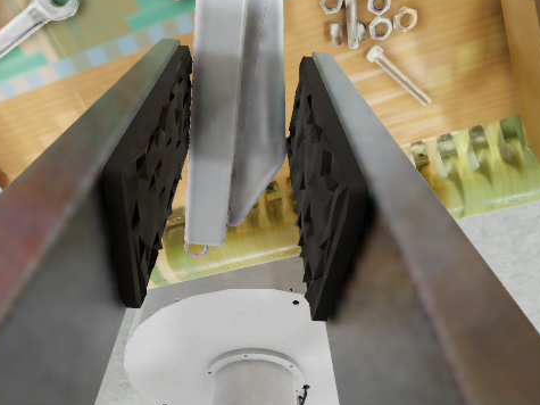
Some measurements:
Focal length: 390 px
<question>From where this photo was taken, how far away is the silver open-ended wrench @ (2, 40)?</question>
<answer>21.8 cm</answer>
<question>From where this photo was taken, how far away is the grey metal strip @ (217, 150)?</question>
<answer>8.7 cm</answer>
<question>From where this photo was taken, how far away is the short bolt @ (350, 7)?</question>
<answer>21.4 cm</answer>
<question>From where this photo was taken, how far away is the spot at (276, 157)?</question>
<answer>9.4 cm</answer>
